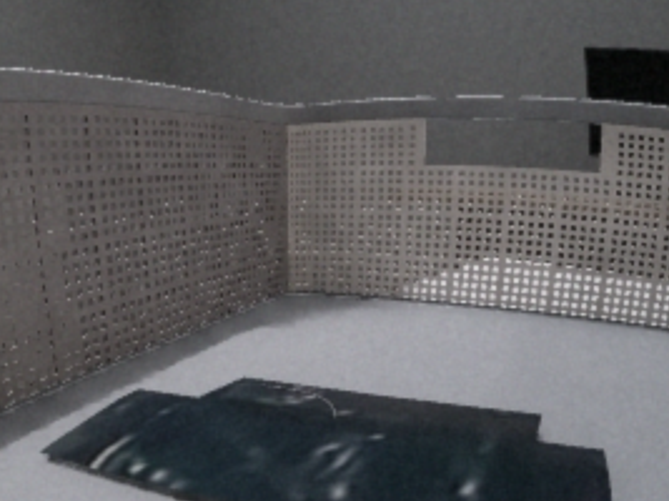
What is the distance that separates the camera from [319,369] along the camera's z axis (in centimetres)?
22.6

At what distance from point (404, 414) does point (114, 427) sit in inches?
3.50

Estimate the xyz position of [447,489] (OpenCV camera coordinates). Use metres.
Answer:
(0.027, 0.054, 0.123)

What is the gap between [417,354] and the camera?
247mm

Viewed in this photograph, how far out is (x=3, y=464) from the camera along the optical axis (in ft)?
0.452

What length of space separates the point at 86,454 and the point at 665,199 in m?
0.315

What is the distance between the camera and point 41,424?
168mm

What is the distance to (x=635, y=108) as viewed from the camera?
0.985 feet

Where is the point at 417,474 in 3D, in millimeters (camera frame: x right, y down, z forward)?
(21, 53, 130)

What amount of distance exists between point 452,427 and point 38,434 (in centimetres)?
13.0

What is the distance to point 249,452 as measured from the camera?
142 mm

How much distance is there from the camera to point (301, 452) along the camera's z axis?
14.2 centimetres

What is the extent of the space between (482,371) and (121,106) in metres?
0.190

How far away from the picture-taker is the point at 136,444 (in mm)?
147

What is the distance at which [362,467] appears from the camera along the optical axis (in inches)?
5.27

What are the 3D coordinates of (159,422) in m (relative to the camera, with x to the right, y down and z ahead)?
(-0.053, 0.051, 0.161)
